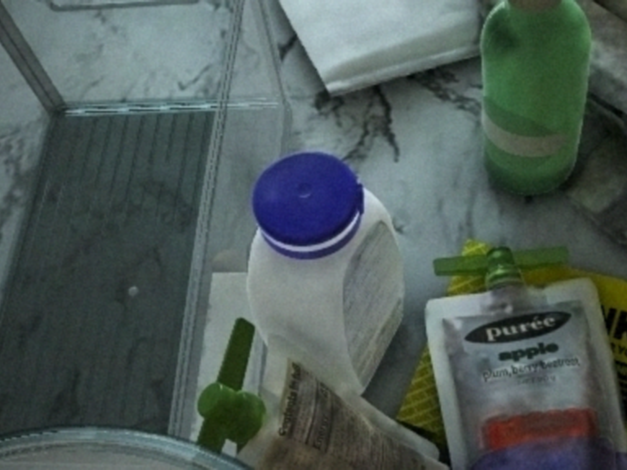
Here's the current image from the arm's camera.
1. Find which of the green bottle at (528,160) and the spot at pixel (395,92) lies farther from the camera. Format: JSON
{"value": "spot at pixel (395,92)"}
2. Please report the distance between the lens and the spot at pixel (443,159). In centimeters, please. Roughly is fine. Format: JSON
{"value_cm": 49}
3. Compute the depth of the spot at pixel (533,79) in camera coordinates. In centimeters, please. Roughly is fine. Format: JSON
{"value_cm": 39}
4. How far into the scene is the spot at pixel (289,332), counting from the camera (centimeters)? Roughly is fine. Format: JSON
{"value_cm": 36}
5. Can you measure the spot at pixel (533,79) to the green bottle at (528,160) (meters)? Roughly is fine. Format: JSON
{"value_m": 0.06}
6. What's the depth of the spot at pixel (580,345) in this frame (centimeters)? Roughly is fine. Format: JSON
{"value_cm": 41}
